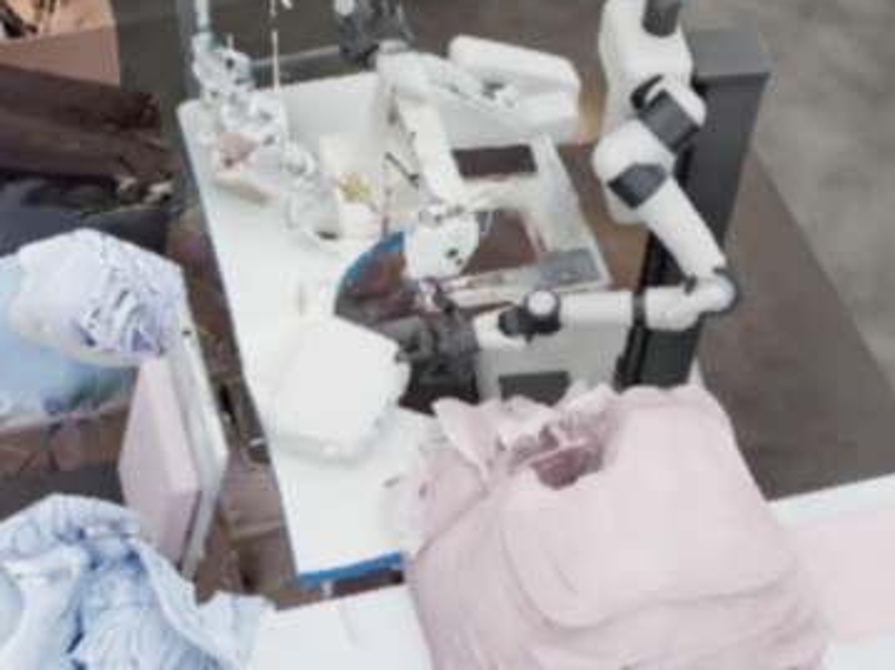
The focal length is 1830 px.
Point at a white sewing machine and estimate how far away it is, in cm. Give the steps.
Position in the image: (440, 113)
Opposite edges: (438, 57), (478, 303)
Size in the image = sqrt((478 - 438)^2 + (303 - 57)^2) = 249 px
Actual size ≈ 47.8 cm
Distance from the camera = focal length * actual size / size in the image = 1830 * 47.8 / 249 = 351.3 cm
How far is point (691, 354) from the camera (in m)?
3.626
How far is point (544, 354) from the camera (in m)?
3.932
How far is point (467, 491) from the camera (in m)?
2.913
